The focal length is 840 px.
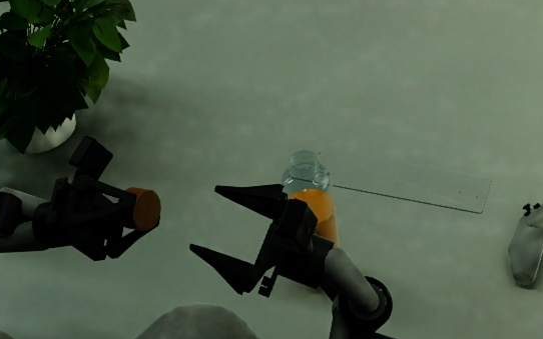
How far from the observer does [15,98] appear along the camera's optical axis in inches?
47.82

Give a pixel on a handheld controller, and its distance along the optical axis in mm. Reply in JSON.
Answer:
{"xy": [524, 254], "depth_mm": 1107}

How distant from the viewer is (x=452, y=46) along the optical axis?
1.513 meters

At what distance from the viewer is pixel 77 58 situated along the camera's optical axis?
1.268 metres

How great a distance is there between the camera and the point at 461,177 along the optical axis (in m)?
1.268

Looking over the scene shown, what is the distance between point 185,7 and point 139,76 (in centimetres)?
23.9

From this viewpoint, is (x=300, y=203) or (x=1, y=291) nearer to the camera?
(x=300, y=203)

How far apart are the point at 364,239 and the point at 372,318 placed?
1.065 feet

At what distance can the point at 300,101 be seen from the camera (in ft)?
4.765

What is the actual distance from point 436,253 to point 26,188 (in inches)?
26.50

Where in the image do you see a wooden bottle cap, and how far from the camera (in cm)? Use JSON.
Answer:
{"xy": [143, 220], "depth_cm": 94.7}

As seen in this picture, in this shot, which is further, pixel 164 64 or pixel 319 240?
pixel 164 64

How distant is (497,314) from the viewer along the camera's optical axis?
42.63 inches

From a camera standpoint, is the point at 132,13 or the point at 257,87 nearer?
the point at 132,13

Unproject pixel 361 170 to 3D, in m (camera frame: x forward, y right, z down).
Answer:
(1.305, 0.139, 0.001)

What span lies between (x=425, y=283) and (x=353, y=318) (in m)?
0.274

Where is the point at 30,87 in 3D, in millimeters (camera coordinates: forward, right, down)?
(1247, -364, -124)

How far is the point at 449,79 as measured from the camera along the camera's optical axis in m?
1.445

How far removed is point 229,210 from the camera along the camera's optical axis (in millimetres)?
1279
